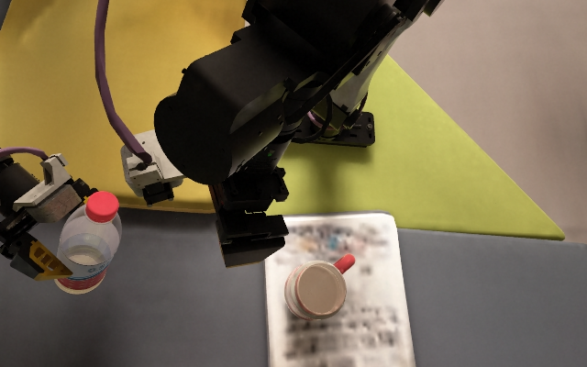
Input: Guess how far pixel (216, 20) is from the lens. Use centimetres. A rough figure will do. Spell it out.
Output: seventy-eight centimetres
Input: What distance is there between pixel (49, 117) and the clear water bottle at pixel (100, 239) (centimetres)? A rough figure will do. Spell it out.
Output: thirty-four centimetres
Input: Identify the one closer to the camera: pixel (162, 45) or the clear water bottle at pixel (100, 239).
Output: the clear water bottle at pixel (100, 239)
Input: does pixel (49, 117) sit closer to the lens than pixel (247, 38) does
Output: no
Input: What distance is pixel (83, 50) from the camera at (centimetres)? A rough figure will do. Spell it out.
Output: seventy-one centimetres
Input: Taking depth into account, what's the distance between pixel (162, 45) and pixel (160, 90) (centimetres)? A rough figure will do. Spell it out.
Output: ten centimetres
